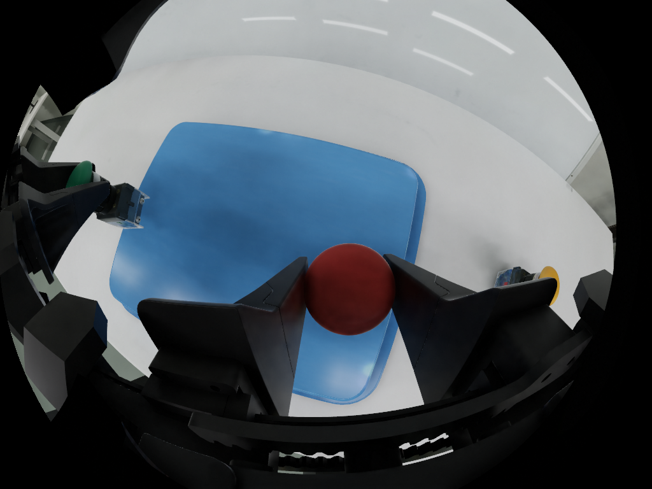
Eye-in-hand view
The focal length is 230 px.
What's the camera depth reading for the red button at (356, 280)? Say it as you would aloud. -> Three inches
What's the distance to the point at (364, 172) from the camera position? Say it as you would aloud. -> Eight inches
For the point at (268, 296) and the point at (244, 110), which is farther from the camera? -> The point at (244, 110)
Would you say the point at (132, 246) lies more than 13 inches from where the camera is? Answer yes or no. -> No
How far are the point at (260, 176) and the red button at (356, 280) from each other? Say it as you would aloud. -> Six inches
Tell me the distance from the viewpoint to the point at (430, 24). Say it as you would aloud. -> Seven inches
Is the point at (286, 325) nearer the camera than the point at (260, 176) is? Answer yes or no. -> Yes
